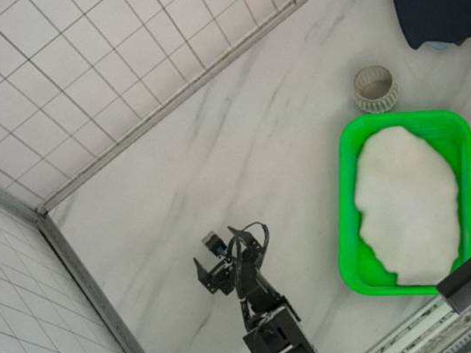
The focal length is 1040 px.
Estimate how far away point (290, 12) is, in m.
2.371
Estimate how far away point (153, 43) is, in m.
2.181
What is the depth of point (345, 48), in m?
2.295
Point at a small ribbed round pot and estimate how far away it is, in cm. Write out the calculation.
Position in the image: (379, 88)
Edges: (353, 89), (398, 89)
Apparent size = 398 - 353 = 45 px
Actual size ≈ 9.6 cm
Depth = focal length · actual size / apparent size = 1040 · 9.6 / 45 = 221.9 cm
